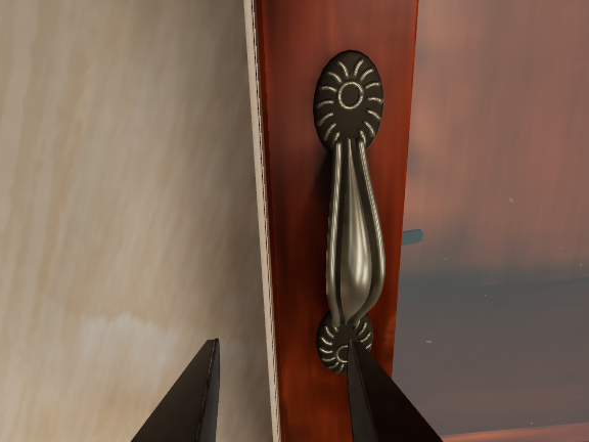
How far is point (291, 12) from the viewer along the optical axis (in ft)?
0.327

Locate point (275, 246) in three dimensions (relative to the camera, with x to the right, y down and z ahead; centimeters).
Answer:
(-0.3, 0.4, 12.2)

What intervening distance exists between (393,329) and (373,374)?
0.046 metres

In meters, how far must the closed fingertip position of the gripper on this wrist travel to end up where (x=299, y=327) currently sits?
0.028

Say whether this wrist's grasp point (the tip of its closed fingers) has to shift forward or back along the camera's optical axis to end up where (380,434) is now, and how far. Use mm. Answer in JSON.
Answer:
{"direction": "back", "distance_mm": 28}

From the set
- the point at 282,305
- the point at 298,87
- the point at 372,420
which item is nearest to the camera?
the point at 372,420

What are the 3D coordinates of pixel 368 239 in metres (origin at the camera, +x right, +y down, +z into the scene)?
(0.011, 0.003, 0.112)

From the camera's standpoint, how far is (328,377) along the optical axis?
14.1cm

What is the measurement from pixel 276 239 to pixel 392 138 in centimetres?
2.4

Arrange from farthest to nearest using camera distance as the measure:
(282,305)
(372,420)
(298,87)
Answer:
(282,305)
(298,87)
(372,420)

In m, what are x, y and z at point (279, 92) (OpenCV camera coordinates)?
(-0.002, -0.018, 0.106)

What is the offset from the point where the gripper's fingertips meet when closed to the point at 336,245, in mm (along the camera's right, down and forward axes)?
(8, -14, 7)

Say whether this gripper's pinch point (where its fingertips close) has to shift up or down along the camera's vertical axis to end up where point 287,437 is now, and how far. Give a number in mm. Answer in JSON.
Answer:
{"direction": "down", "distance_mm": 25}

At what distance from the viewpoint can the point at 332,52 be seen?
10.4cm

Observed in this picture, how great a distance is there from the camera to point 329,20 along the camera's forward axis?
0.331 ft

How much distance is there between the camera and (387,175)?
0.382 ft

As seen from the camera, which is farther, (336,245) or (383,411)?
(336,245)

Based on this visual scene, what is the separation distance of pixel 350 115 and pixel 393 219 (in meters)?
0.021

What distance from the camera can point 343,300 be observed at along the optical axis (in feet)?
0.386

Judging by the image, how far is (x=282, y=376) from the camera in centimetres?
14.0

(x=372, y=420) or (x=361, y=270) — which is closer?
(x=372, y=420)

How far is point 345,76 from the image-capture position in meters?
0.104

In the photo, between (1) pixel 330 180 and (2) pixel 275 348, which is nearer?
(1) pixel 330 180

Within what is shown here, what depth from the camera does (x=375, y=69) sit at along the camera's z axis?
10.5 centimetres
